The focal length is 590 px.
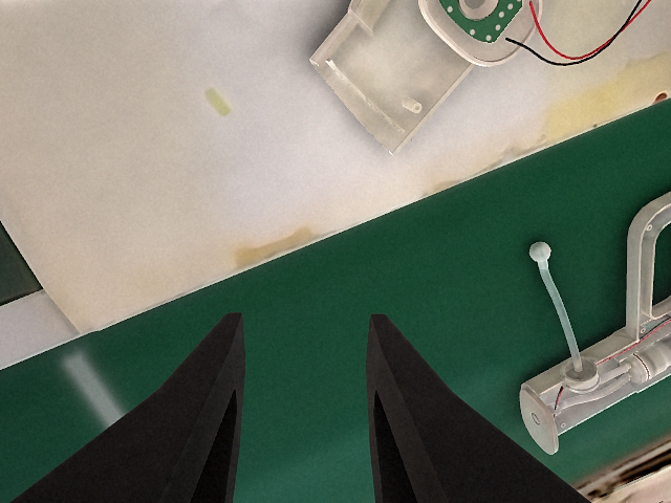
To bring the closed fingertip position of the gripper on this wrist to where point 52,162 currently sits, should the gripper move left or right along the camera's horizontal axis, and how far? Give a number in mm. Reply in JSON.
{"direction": "left", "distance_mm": 120}

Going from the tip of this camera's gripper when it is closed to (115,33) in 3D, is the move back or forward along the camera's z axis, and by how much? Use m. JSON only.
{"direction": "forward", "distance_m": 0.124}

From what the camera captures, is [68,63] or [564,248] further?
[564,248]

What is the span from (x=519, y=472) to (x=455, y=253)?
1.152 ft

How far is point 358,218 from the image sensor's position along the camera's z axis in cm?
33.0

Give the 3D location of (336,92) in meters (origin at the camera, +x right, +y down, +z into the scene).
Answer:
(0.000, -0.077, 0.286)

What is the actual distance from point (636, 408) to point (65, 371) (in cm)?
53.7

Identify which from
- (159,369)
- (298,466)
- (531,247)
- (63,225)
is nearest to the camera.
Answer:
(63,225)

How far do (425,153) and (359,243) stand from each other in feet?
0.256

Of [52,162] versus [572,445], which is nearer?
[52,162]

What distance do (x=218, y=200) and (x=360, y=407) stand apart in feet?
0.746

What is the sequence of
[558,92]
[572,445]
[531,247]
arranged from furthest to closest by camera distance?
[572,445] → [531,247] → [558,92]

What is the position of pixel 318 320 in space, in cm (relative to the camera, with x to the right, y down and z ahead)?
(-1.2, 4.6, 39.4)

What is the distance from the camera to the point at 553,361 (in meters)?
0.510

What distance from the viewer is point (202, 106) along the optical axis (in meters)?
0.269

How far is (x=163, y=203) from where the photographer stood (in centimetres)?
28.4

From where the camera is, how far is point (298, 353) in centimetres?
40.2

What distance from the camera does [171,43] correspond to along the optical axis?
0.251 metres

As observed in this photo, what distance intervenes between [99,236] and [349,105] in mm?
138

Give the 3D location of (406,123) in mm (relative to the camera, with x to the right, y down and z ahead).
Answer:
(35, -63, 290)

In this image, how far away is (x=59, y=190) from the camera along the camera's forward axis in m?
0.264

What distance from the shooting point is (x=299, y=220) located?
1.039 feet

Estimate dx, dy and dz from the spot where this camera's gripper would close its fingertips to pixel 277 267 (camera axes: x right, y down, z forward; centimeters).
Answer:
(-3.0, -0.7, 24.4)

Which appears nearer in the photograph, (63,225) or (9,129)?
(9,129)

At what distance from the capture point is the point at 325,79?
281 millimetres

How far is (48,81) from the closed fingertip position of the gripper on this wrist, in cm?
18.9

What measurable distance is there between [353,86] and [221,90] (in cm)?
6.3
